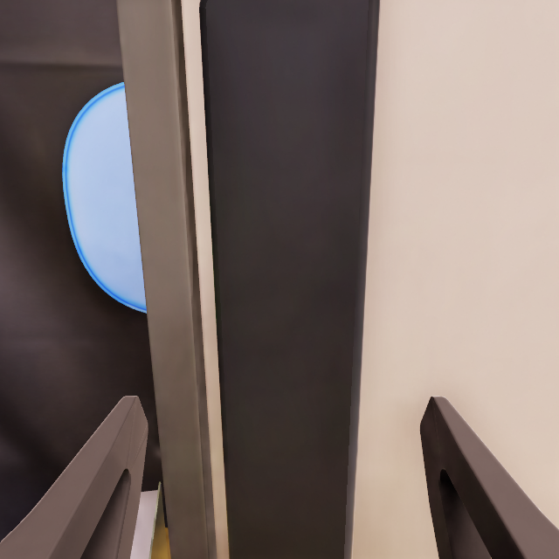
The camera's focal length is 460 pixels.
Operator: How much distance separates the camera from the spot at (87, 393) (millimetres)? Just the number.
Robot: 726
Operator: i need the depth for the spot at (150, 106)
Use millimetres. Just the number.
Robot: 122
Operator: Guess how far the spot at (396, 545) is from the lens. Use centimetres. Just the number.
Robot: 14.3
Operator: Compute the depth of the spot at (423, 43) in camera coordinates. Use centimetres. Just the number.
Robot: 10.1
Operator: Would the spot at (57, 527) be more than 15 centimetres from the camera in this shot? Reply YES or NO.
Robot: NO
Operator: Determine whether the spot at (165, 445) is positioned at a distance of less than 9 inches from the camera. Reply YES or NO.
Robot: YES
